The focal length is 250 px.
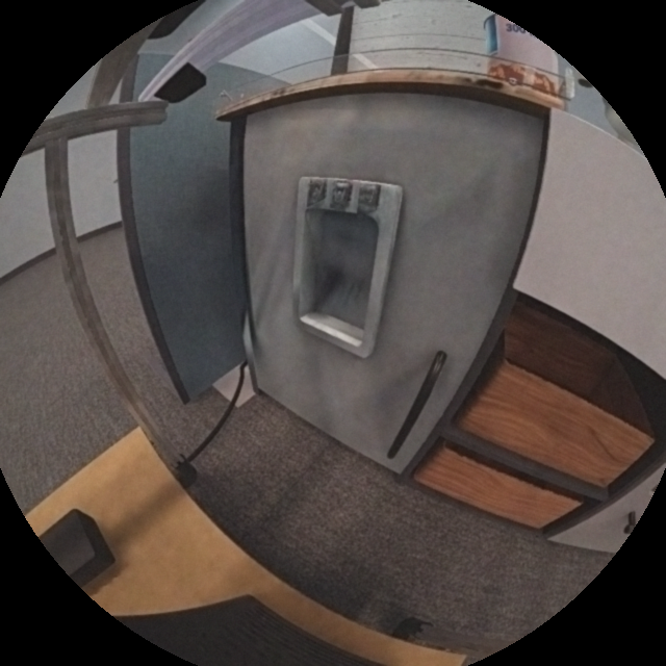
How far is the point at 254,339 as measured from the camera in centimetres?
41.0

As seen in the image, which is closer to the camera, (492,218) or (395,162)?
(492,218)

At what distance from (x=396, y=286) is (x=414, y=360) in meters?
0.080

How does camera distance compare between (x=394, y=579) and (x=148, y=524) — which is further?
(x=394, y=579)

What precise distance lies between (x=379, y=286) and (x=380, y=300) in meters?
0.013

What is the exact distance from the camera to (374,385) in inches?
11.71

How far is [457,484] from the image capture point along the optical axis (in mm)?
302

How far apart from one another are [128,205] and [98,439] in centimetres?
47.4

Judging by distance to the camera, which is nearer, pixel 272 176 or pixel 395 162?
pixel 395 162

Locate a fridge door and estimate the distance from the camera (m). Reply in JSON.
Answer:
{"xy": [382, 333], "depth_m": 0.256}

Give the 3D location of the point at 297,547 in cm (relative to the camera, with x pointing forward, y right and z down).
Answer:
(26.7, -5.3, 31.9)

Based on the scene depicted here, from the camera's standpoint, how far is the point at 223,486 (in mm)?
333

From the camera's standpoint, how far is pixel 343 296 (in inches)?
11.15

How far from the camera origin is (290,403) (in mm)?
439

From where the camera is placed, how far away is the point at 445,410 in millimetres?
248

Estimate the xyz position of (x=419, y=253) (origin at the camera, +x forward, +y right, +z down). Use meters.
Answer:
(0.196, 0.074, -0.068)

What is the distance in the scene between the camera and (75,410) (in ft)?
1.167

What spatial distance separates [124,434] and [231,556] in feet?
1.358
